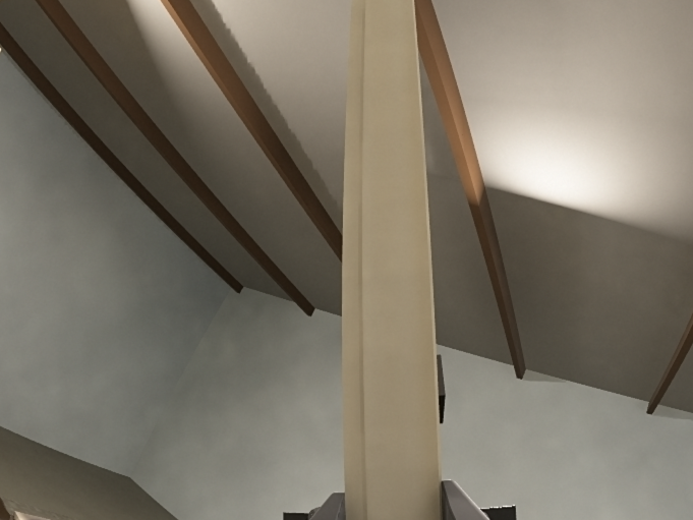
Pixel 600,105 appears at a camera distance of five feet.
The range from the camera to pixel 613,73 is five feet.
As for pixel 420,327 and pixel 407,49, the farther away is pixel 407,49.
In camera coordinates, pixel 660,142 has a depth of five feet.
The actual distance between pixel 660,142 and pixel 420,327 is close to six feet.
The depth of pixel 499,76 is six feet.
